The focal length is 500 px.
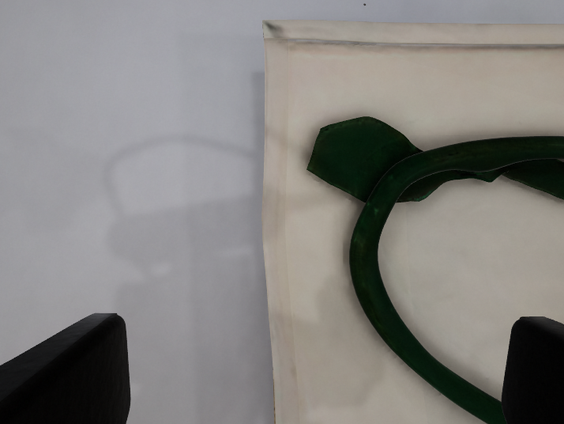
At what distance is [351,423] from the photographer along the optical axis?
25.0 cm

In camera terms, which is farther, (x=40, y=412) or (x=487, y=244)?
(x=487, y=244)

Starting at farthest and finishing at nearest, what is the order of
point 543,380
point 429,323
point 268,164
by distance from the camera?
1. point 429,323
2. point 268,164
3. point 543,380

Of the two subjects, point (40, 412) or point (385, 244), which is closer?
point (40, 412)

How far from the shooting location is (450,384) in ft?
0.826

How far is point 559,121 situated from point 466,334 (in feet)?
0.425

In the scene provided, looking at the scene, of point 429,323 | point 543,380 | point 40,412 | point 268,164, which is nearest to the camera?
point 40,412

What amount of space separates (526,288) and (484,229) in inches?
1.61

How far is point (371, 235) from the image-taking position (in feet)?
0.835

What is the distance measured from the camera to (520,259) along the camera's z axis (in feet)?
0.942

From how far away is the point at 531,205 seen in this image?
28.7 cm

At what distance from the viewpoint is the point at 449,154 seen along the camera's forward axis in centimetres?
25.8

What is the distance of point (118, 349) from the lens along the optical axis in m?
0.091

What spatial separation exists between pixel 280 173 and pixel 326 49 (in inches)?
2.78

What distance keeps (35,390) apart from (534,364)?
3.12 inches

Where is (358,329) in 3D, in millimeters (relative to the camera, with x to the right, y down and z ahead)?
(40, 62, 267)

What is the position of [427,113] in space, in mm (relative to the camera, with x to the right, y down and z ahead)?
(80, -54, 274)

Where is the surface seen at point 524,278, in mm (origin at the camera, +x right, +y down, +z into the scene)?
(138, 38, 286)

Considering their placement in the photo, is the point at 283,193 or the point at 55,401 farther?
the point at 283,193

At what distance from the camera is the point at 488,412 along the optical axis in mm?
250

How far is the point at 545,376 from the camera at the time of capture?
0.085 metres

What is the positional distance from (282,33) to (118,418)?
213 millimetres

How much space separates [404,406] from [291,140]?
14.9 centimetres
